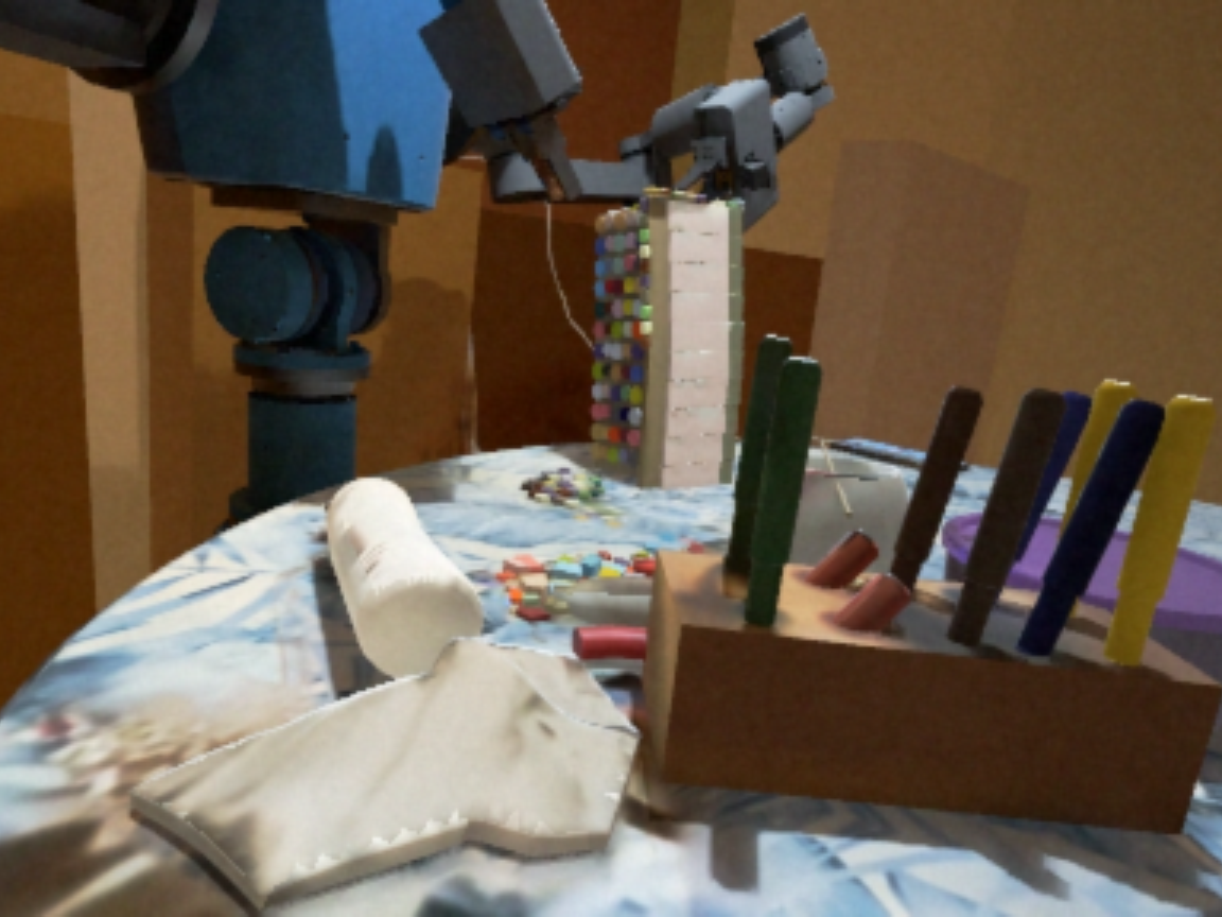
Q: how long the mosaic box is? No need to be exact.
A: 27 cm
Q: How far is the white glue bottle near column 408, row 625 from me, looking through this camera? No need to be exact.
A: 35 cm
Q: Who's farther from the camera here, the crumpled cloth near column 370, row 807 or the mosaic box?
A: the mosaic box
Q: teleop here, will the mosaic box fit between the pads at 30 cm open? Reply YES or NO.
A: YES
Q: Looking at this photo, what's the depth of the reddish-brown cylinder near column 848, row 549? No need to be exact.
A: 35 cm
Q: What's the distance between the white glue bottle near column 408, row 625 and the reddish-brown cylinder near column 848, row 549? No need to be exact.
A: 20 cm
Q: Next, the distance between the crumpled cloth near column 370, row 807 and the mosaic box near column 685, row 323. No need to be exact.
A: 55 cm
